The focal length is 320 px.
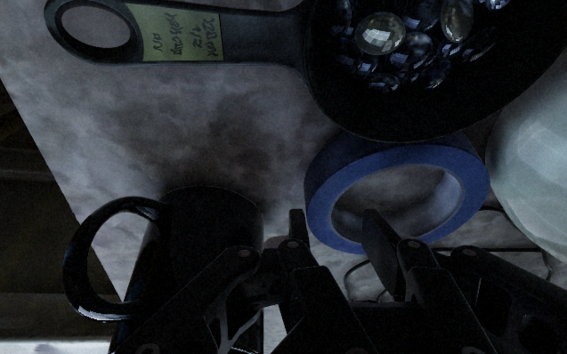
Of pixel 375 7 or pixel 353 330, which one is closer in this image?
pixel 353 330

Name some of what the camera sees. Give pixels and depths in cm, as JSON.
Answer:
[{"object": "small rounded bead", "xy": [391, 34], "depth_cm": 11.1}, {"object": "black cord", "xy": [548, 267], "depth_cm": 29.9}]

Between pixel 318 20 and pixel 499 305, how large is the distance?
0.397 ft

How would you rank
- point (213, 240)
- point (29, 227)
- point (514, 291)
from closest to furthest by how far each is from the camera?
1. point (514, 291)
2. point (213, 240)
3. point (29, 227)

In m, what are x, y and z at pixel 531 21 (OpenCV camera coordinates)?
(0.089, -0.056, 0.114)

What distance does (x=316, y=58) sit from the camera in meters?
0.13

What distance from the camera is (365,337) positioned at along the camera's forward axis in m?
0.07

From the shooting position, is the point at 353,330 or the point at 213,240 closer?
the point at 353,330

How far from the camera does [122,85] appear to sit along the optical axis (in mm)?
152

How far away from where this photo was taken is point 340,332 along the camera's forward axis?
0.07m

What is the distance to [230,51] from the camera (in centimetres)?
10.3

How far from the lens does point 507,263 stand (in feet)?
0.36

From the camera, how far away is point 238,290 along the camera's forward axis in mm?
113

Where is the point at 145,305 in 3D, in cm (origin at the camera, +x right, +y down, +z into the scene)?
(-6.7, 6.3, 15.4)

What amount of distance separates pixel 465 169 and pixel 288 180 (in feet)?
0.33

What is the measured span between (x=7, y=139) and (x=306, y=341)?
1.11m

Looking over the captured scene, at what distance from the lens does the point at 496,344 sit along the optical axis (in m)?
0.08

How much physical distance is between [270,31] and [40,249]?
33.49 inches
